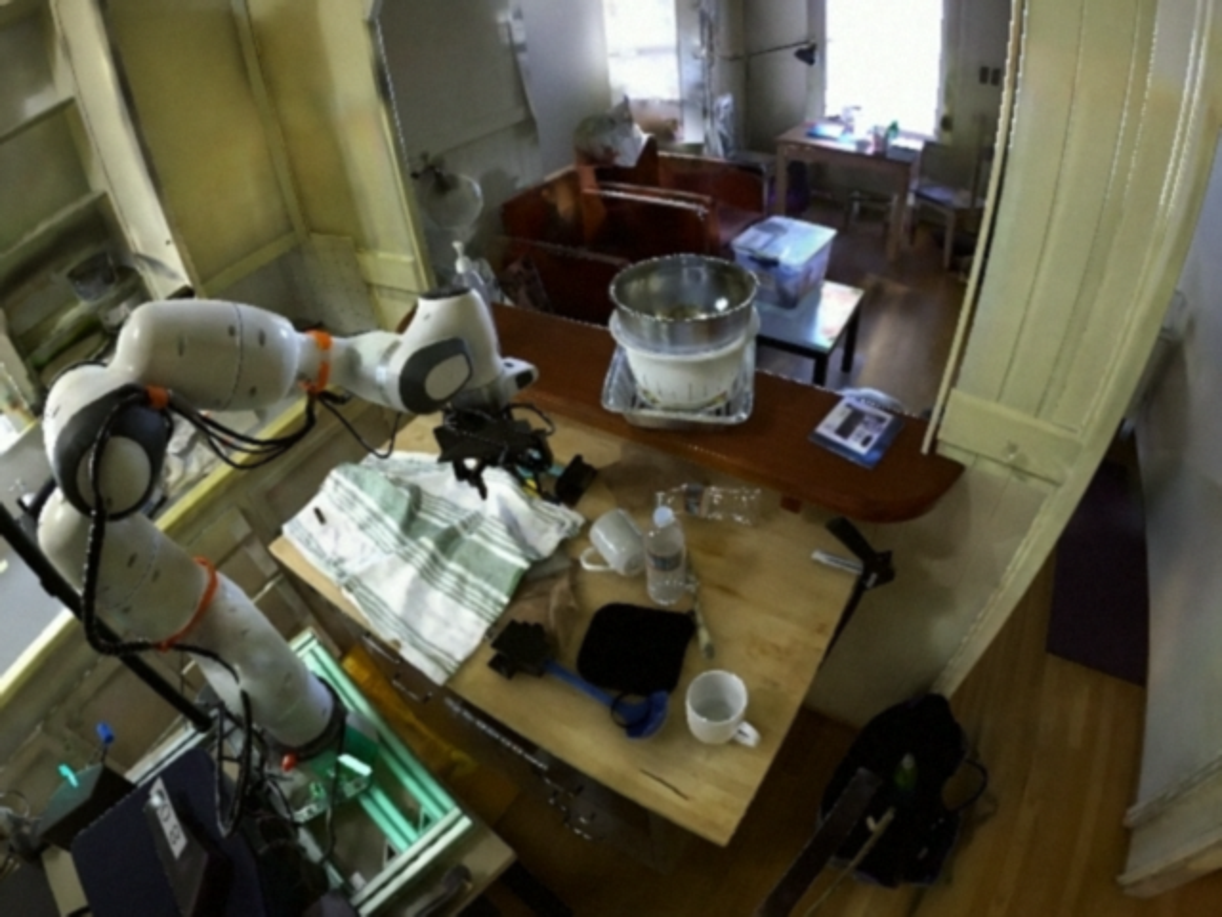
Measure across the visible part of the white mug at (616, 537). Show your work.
Real span: about 10.7 cm
Edges: (611, 570), (621, 510)
Apparent span = sqrt((621 - 611)^2 + (570 - 510)^2) = 61 px
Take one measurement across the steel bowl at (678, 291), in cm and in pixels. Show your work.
Real span: about 22.4 cm
Edges: (614, 305), (751, 305)
Apparent span = 751 - 614 = 137 px
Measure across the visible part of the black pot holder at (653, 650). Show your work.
Real span: about 16.5 cm
Edges: (584, 637), (685, 656)
Apparent span = sqrt((685 - 584)^2 + (656 - 637)^2) = 103 px
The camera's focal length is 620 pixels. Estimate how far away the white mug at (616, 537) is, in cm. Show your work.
Depth = focal length * real span / apparent span = 620 * 10.7 / 61 = 108.8 cm
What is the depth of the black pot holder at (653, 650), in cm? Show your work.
Depth = focal length * real span / apparent span = 620 * 16.5 / 103 = 99.3 cm
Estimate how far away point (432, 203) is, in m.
2.06
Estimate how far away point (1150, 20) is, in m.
0.41
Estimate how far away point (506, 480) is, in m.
1.23
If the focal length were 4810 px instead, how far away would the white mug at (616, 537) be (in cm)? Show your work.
Depth = focal length * real span / apparent span = 4810 * 10.7 / 61 = 843.7 cm
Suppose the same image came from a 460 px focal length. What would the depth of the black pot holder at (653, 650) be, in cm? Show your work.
Depth = focal length * real span / apparent span = 460 * 16.5 / 103 = 73.7 cm
